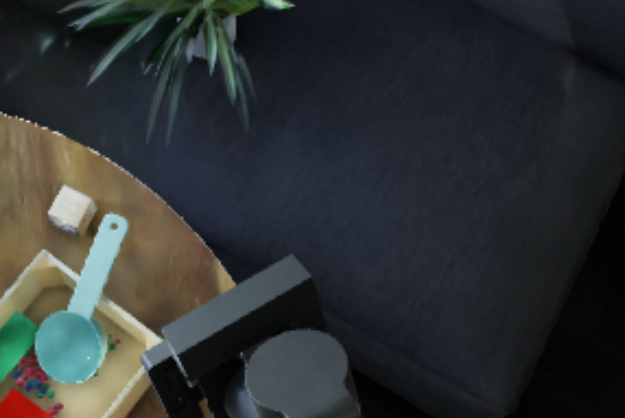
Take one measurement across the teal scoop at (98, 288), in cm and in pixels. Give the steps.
Real size ≈ 14.0 cm
Opposite edges: (54, 378), (128, 229)
Size in the image = √((128 − 54)² + (378 − 229)²) = 166 px
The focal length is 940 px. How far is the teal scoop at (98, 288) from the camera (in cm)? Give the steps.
Distance = focal length × real size / size in the image = 940 × 14.0 / 166 = 79.3 cm
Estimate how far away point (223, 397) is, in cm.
61.0
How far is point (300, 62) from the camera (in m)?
1.70
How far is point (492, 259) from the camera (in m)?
1.58
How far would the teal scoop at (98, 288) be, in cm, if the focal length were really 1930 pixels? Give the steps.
Distance = focal length × real size / size in the image = 1930 × 14.0 / 166 = 162.8 cm
